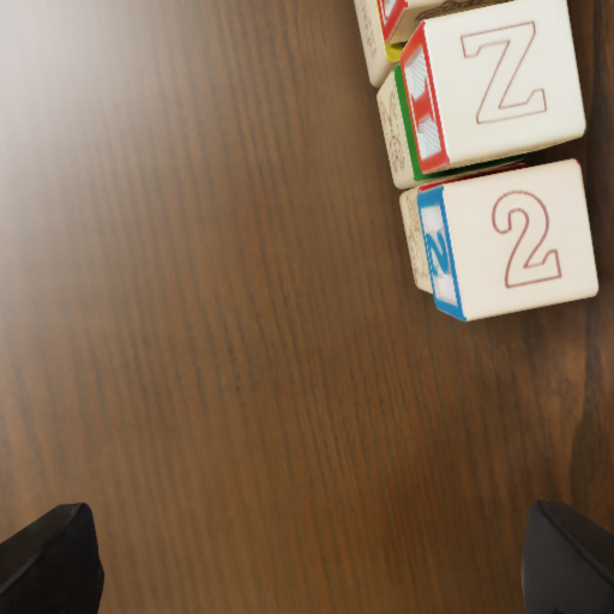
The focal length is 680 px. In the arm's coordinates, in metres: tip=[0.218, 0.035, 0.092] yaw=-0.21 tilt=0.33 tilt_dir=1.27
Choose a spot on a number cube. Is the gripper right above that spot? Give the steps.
Number cube: pixel (493, 253)
Spot straight below the gripper: (298, 374)
Offset right in the image ≈ 0.040 m
Offset up in the image ≈ 0.038 m
Image right, in the arm's axes = (cos(yaw), sin(yaw)) = (cos(-0.21), sin(-0.21)) = (0.978, -0.208)
Image up, in the arm's axes = (-sin(yaw), cos(yaw)) = (0.208, 0.978)
Move = offset right × image right + offset up × image up = 0.040 × (0.978, -0.208) + 0.038 × (0.208, 0.978) = (0.047, 0.029) m
Goal = tip + move = (0.218, 0.035) + (0.047, 0.029) = (0.265, 0.064) m
Length of the move = √(0.047² + 0.029²) = 0.055 m
Lined up (within 0.02 m)? 0.055 ≥ 0.02, so no
